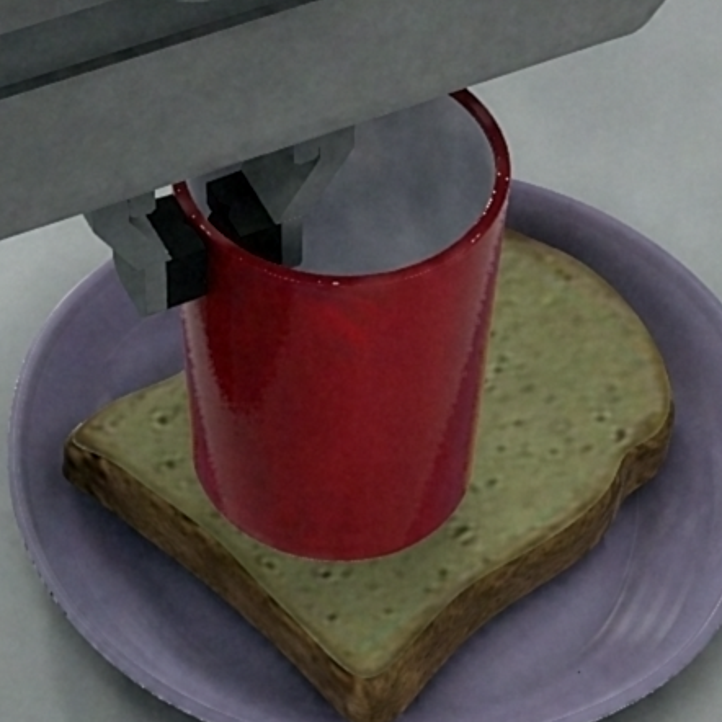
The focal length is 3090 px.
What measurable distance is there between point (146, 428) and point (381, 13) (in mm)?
220

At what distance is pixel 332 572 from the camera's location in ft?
2.529

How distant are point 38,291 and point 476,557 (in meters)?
0.169

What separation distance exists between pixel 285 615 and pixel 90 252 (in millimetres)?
163

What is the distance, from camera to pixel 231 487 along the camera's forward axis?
70.4 cm

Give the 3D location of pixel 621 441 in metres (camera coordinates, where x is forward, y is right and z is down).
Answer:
(0.803, 0.068, 0.021)

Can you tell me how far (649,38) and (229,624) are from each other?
258 millimetres

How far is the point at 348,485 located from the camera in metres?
0.687

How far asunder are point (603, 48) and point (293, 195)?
0.320m

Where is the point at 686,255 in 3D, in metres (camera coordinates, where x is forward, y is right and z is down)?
(0.887, 0.093, -0.030)

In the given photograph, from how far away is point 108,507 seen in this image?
2.626ft

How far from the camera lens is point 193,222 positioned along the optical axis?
0.647 metres

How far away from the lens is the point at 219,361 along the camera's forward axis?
672mm

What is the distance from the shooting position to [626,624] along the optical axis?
0.788 meters

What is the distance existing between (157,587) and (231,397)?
13.3 cm

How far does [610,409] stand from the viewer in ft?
2.656

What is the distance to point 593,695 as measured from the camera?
2.508ft

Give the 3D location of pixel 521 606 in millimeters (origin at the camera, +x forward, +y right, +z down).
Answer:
(797, 42, 63)
